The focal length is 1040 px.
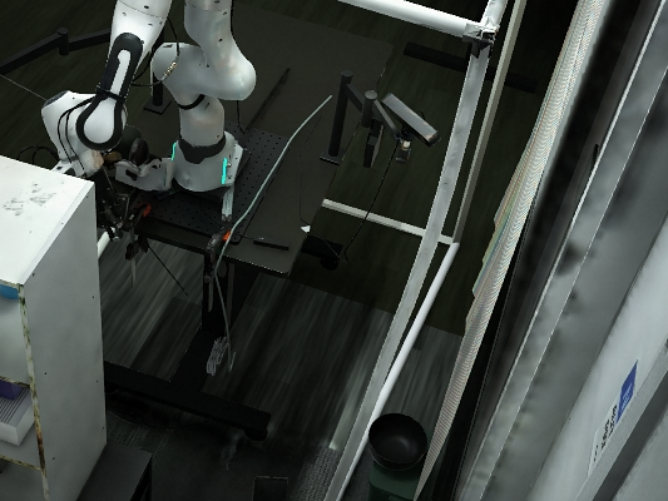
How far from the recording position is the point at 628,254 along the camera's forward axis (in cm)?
190.0

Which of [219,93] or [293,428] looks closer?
[219,93]

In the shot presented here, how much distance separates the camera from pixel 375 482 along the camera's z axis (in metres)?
3.108

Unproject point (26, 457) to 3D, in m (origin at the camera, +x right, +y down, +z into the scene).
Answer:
(-0.674, 0.456, 2.289)

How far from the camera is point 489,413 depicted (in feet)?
9.077

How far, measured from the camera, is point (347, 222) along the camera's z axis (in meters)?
4.108

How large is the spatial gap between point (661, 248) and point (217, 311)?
189.0cm

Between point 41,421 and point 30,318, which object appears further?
point 41,421

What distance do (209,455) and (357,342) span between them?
0.700 meters

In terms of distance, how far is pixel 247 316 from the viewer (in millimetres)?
3701

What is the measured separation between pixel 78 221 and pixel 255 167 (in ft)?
3.034

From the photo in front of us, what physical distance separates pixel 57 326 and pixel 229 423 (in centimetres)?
124.7

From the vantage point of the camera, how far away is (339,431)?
3406 millimetres

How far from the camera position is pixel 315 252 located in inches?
149.57

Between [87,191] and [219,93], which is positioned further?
[219,93]

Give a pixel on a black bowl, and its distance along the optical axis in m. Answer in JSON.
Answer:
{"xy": [396, 431], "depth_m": 3.230}

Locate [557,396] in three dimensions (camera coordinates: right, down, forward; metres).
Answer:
(0.475, 0.311, 2.213)

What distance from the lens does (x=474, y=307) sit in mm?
3507
